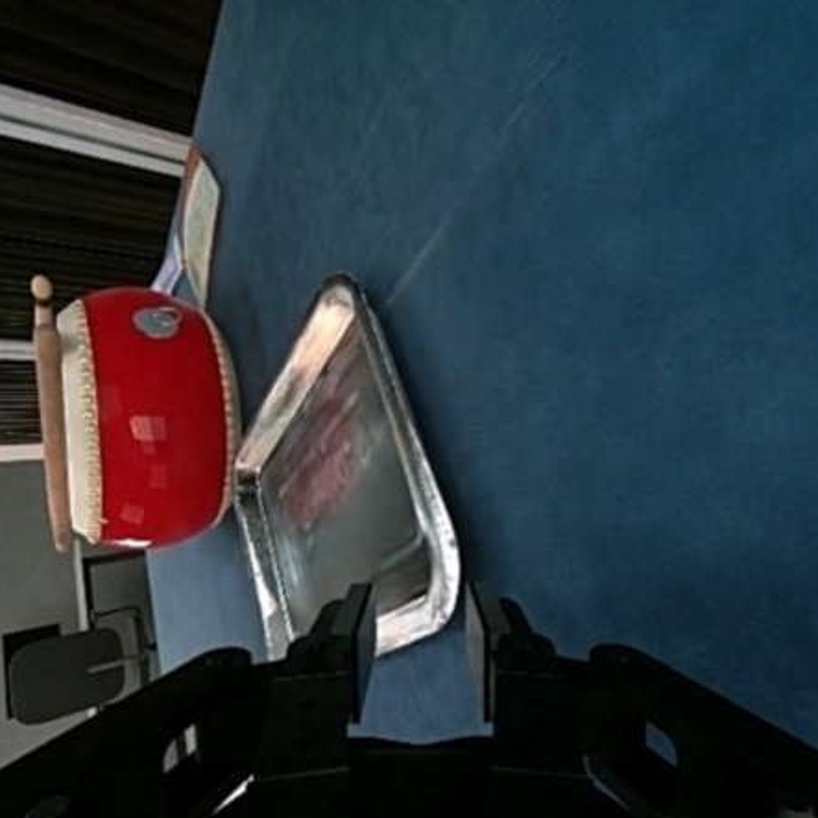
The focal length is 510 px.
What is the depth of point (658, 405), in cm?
14.3
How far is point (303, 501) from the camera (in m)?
0.34
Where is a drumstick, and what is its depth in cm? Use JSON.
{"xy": [50, 410], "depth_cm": 39.7}
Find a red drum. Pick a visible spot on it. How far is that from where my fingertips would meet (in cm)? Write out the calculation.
Where the fingertips would meet: pixel (421, 624), depth ≈ 14.9 cm
Red drum: pixel (165, 418), depth ≈ 38.4 cm
Forward = object depth - fingertip depth = 38.4 - 14.9 = 23.5 cm
Right of the fingertips ≈ -19.4 cm
Down from the fingertips ≈ -7.9 cm
Total distance = sqrt(forward^2 + right^2 + down^2) = sqrt(23.5^2 + (-19.4)^2 + (-7.9)^2) = 31.5 cm
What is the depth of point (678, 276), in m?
0.14
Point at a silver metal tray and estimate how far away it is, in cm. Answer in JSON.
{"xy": [355, 503], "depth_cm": 28.5}
